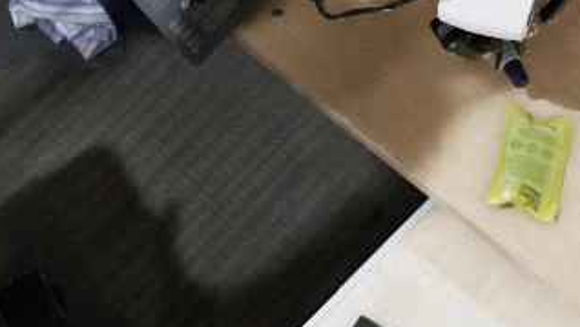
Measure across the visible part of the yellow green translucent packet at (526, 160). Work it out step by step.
True size ~ 6.1 cm
Edge pixels: (498, 154), (565, 170)
Size in the image = sqrt((565 - 498)**2 + (170 - 154)**2) = 69 px
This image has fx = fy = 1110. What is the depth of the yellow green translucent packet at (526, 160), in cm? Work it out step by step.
Depth = focal length * true size / size in the image = 1110 * 6.1 / 69 = 98.1 cm
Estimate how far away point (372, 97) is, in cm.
101.6
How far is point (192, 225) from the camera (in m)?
1.79
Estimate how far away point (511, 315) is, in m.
1.00
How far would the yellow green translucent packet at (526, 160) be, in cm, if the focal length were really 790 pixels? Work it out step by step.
Depth = focal length * true size / size in the image = 790 * 6.1 / 69 = 69.8 cm
